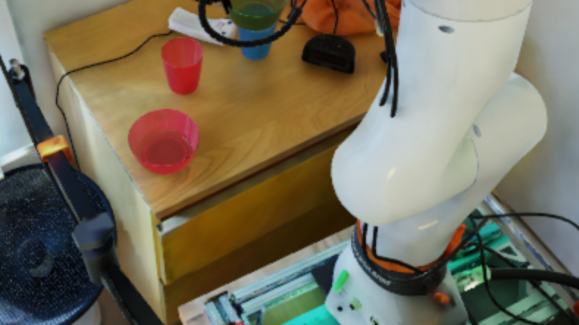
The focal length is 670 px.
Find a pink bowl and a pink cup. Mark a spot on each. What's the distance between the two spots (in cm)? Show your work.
Pink bowl: pixel (171, 138), depth ≈ 116.3 cm
Pink cup: pixel (178, 72), depth ≈ 116.6 cm
Difference across the image ≈ 11.6 cm
Depth difference = 116.6 − 116.3 = 0.3 cm
Straight-line distance = √(difference across the image² + depth difference²) = √(11.6² + 0.3²) = 11.6 cm
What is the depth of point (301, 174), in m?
1.23
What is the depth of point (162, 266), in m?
1.21
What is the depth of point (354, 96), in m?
1.23
